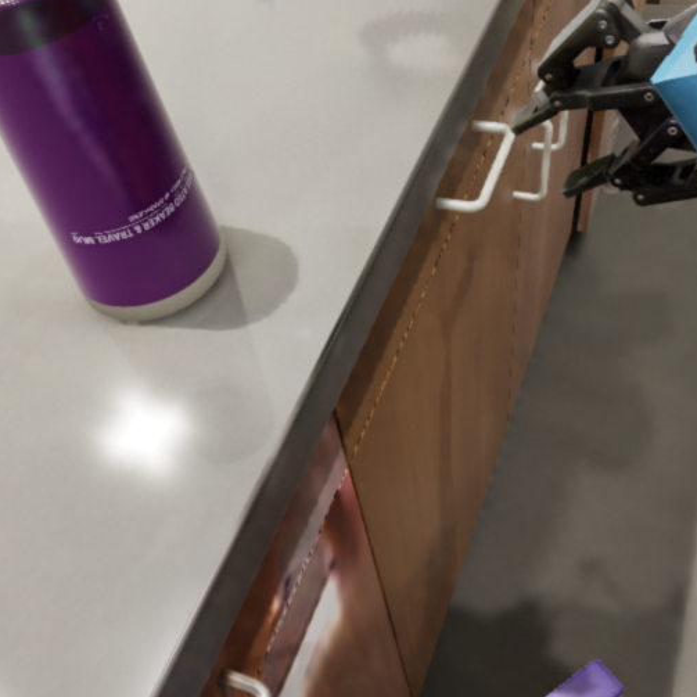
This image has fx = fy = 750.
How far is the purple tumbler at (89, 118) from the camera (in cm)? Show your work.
Actual size ≈ 7.1 cm
Edges: (11, 158), (156, 85)
Size in the image = √((156 − 11)² + (158 − 85)²) = 162 px
Depth = focal length × actual size / size in the image = 750 × 7.1 / 162 = 32.9 cm
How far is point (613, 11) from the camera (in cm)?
40.1
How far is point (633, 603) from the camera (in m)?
1.20
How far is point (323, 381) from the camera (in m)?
0.37
